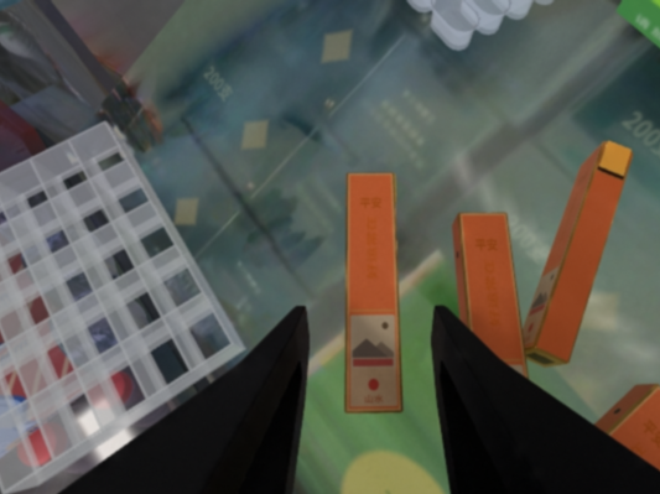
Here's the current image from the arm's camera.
how much distance between gripper fingers and the orange rectangular box at (365, 329)
Give it in cm. 1.5 centimetres
What is the forward (approach-axis) distance from the jaw tips to the surface at (581, 254)? Give it in cm. 2.5 centimetres
am I lined up on the surface at (474, 311) to within 2 centimetres nope
Is the surface at (581, 254) left or right of the robot hand? right
